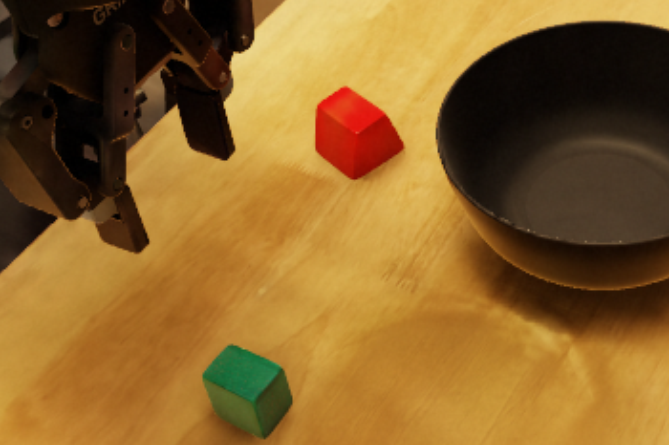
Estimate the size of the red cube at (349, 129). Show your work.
True span ≈ 5.0 cm
Edge pixels: (328, 97), (375, 167)
Span in pixels = √((375 - 328)² + (167 - 97)²) = 84 px
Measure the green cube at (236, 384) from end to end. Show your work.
True span ≈ 4.7 cm
Edge pixels: (206, 370), (288, 410)
Span in pixels = √((288 - 206)² + (410 - 370)²) = 91 px
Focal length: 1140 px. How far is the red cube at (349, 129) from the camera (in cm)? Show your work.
Depth = focal length × true span / span in pixels = 1140 × 5.0 / 84 = 67.9 cm
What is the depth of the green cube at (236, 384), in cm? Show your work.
Depth = focal length × true span / span in pixels = 1140 × 4.7 / 91 = 58.9 cm
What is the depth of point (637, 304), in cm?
59.0
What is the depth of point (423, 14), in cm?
78.5
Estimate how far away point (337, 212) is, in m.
0.660
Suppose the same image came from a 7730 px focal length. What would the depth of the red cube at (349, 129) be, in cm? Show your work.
Depth = focal length × true span / span in pixels = 7730 × 5.0 / 84 = 460.1 cm
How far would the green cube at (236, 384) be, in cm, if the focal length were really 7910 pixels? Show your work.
Depth = focal length × true span / span in pixels = 7910 × 4.7 / 91 = 408.5 cm
